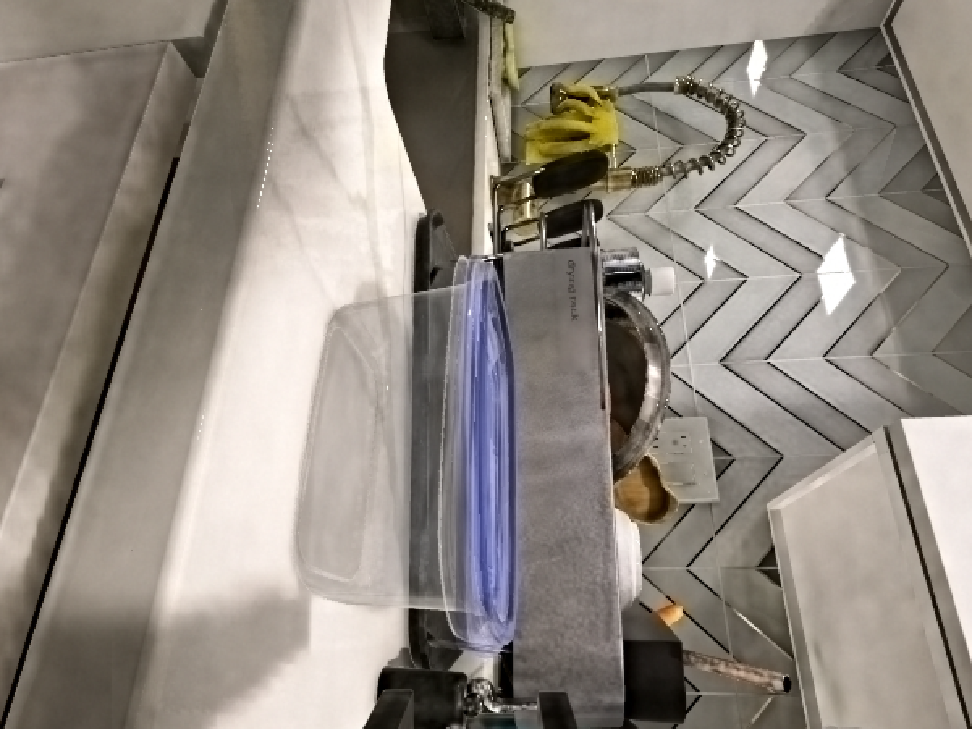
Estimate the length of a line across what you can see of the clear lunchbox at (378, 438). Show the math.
Physical span ≈ 12.4 cm
Opposite edges: (373, 606), (384, 297)
Apparent span = √((384 − 373)² + (606 − 297)²) = 309 px
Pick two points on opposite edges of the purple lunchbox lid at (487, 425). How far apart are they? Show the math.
Physical span ≈ 15.1 cm
Opposite edges: (485, 659), (490, 263)
Apparent span = √((490 − 485)² + (659 − 263)²) = 396 px
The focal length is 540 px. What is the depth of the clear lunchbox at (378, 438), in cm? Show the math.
Depth = focal length × physical span / apparent span = 540 × 12.4 / 309 = 21.7 cm
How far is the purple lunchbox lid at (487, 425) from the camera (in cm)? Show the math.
Depth = focal length × physical span / apparent span = 540 × 15.1 / 396 = 20.6 cm
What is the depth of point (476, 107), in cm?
89.6
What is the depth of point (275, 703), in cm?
18.5
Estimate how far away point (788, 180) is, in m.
0.94
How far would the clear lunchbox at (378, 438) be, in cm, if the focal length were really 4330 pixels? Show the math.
Depth = focal length × physical span / apparent span = 4330 × 12.4 / 309 = 173.8 cm
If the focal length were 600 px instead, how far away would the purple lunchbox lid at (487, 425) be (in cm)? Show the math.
Depth = focal length × physical span / apparent span = 600 × 15.1 / 396 = 22.9 cm
